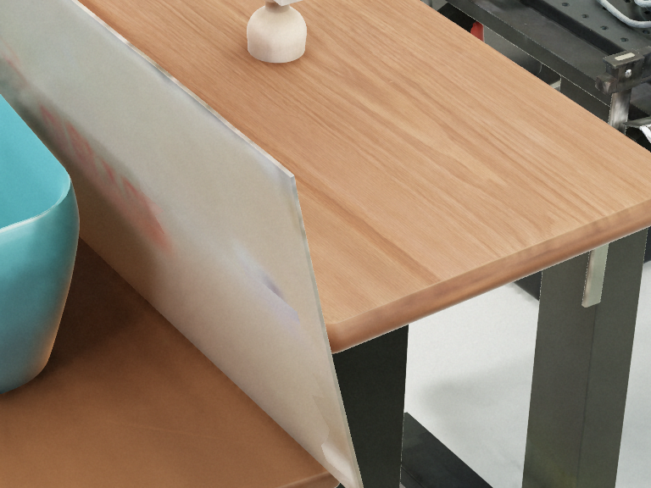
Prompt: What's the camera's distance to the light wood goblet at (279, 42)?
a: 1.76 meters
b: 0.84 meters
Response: a

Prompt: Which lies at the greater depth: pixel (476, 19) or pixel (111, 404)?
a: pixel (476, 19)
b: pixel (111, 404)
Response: a

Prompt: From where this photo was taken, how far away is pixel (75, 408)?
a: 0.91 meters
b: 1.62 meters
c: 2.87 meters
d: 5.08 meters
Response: b

